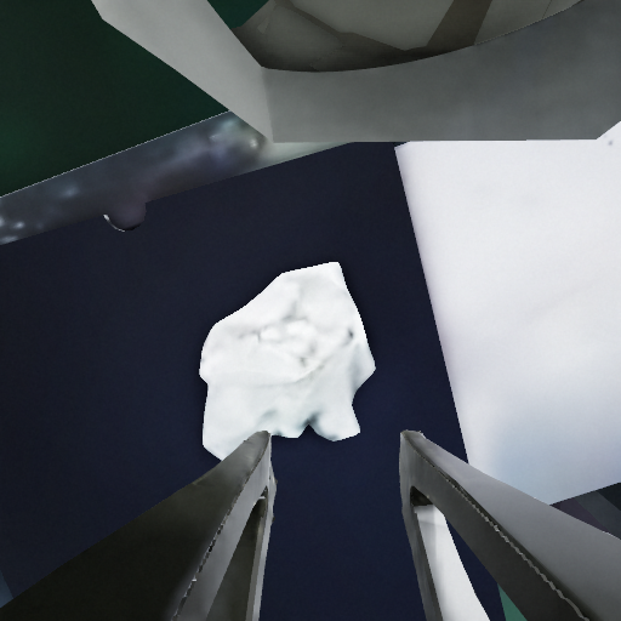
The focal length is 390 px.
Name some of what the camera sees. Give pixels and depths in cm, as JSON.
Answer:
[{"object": "grey conveyor rail", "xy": [131, 167], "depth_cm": 27.2}, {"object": "white rag", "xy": [292, 348], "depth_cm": 27.8}]

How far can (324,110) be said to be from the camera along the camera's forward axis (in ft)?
0.058

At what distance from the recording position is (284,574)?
1.030 ft

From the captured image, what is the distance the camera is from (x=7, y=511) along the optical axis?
1.000ft

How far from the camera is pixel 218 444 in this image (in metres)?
0.292

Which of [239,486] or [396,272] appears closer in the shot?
[239,486]

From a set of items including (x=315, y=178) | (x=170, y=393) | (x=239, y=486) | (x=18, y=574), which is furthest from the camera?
(x=18, y=574)

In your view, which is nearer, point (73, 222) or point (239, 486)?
point (239, 486)

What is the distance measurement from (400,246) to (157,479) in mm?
253

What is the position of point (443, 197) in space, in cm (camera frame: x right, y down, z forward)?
(9.3, -8.0, 27.6)

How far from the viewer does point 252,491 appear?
74 mm

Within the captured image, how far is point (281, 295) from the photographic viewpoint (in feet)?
0.898

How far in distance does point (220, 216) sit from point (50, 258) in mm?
124

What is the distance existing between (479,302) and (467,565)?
21.2 cm

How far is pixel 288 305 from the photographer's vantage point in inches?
10.77

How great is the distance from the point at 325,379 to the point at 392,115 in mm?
272

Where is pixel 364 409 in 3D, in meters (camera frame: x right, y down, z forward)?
(0.040, 0.074, 0.293)

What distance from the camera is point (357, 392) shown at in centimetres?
29.1
